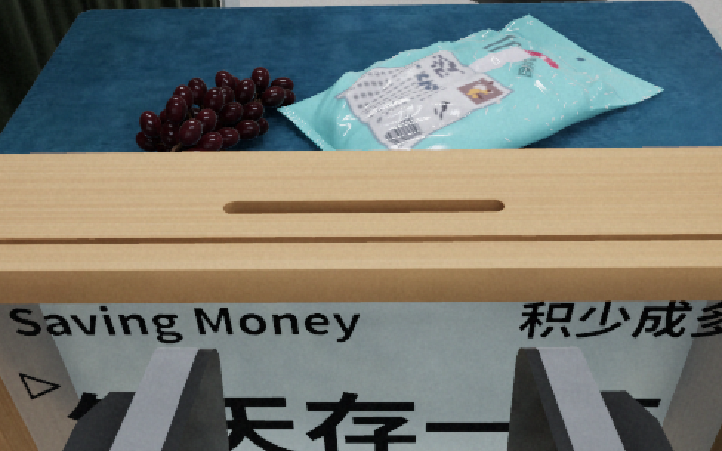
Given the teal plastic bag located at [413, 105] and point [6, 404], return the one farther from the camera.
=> The teal plastic bag located at [413, 105]
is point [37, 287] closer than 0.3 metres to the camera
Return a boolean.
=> True
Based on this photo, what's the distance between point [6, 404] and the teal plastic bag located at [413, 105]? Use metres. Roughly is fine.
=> 0.42 metres
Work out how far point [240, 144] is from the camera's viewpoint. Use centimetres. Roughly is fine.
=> 63 centimetres
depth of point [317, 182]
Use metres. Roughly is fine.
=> 0.20 metres
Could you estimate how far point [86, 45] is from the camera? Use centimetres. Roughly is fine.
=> 76 centimetres
